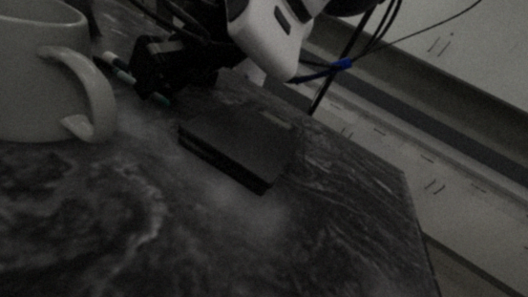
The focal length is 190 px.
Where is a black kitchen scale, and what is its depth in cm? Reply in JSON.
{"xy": [248, 139], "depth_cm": 24.1}
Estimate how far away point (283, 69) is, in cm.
15.6
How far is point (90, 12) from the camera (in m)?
0.326
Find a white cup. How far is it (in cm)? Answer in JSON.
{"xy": [35, 94], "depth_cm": 14.2}
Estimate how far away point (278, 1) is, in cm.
14.5
